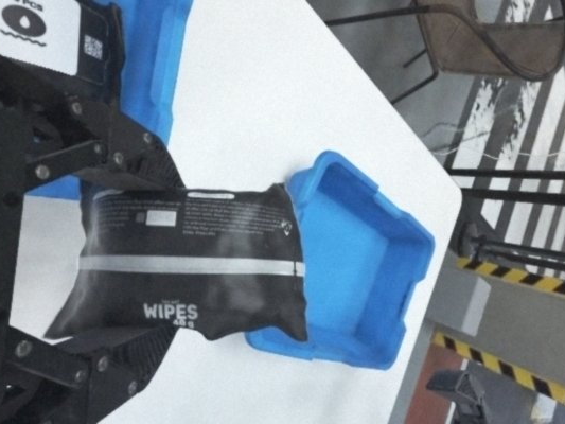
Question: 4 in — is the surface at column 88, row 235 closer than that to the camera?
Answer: No

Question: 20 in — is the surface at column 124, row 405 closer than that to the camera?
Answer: Yes

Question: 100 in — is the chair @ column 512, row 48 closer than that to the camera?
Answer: Yes

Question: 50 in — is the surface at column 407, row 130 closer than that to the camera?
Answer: Yes

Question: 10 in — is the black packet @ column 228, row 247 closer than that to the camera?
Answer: Yes

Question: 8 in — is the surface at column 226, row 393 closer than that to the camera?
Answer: No

